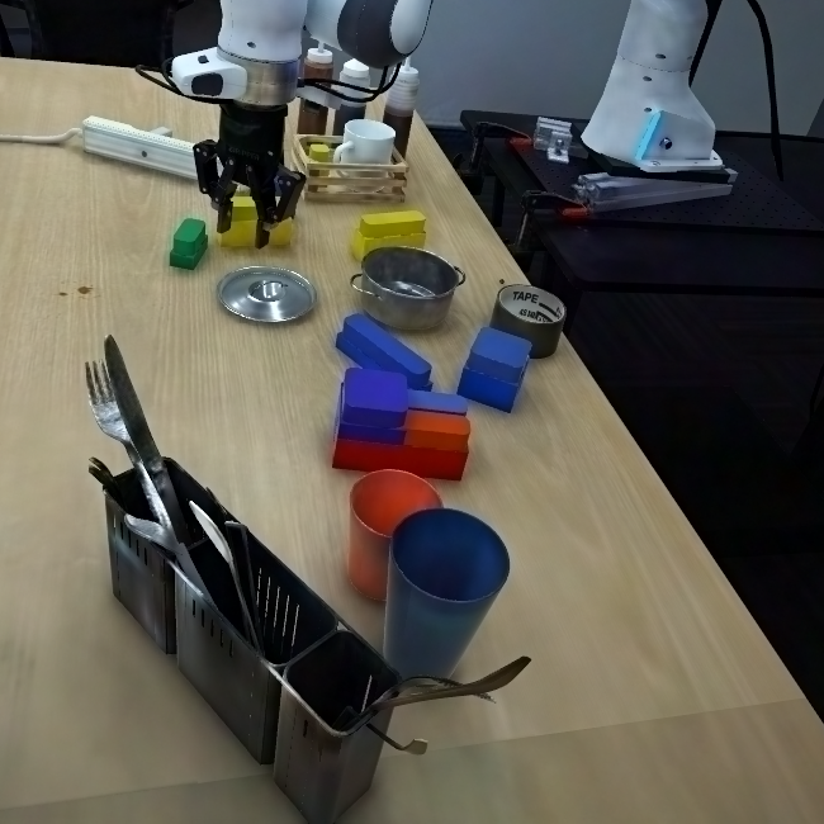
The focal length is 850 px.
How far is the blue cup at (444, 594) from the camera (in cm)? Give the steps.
True size: about 7.9 cm
Endpoints: (386, 591), (496, 597)
Size in pixels = sqrt((496 - 386)^2 + (597 - 591)^2) = 110 px
Depth = focal length * true size / size in pixels = 850 * 7.9 / 110 = 61.0 cm
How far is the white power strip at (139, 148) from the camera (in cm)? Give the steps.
True size: about 5.4 cm
Endpoints: (135, 166), (144, 130)
Size in pixels = sqrt((144 - 135)^2 + (166 - 130)^2) = 37 px
Depth = focal length * true size / size in pixels = 850 * 5.4 / 37 = 124.1 cm
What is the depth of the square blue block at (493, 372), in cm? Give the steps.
True size: about 8.4 cm
Endpoints: (482, 404), (507, 333)
Size in pixels = sqrt((507 - 482)^2 + (404 - 333)^2) = 75 px
Depth = focal length * true size / size in pixels = 850 * 8.4 / 75 = 95.2 cm
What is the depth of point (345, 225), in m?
1.230
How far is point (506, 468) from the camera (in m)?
0.855
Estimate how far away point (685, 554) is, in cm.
79.6
